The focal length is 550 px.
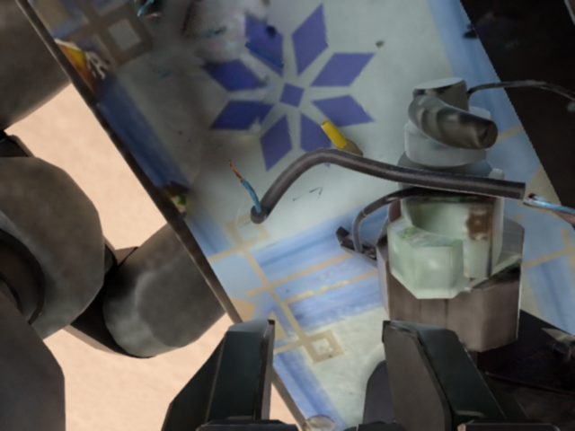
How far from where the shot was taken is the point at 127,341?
0.46 metres

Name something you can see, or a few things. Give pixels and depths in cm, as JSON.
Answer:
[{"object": "black cable", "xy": [398, 175], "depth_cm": 21.9}]

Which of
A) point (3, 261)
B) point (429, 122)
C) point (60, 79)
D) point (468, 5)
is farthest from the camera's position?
point (60, 79)

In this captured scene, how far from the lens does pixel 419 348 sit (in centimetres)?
9.9

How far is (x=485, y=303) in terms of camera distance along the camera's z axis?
0.23 metres

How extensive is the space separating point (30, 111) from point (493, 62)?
1.104 ft

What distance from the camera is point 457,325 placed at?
242mm

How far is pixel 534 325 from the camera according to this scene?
292 mm

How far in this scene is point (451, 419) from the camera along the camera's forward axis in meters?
0.08

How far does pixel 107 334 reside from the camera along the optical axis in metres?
0.46

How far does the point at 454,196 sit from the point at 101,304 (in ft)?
1.10

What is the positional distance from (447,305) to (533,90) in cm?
11.1

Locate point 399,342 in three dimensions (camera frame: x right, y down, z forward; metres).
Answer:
(0.023, 0.026, 0.114)

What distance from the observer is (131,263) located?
0.47 meters

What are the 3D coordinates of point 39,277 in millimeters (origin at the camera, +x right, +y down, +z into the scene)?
(-169, 43, 378)

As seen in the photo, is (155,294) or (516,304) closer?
(516,304)

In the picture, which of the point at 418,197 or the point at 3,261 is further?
the point at 3,261

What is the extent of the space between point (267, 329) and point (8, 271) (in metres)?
0.29
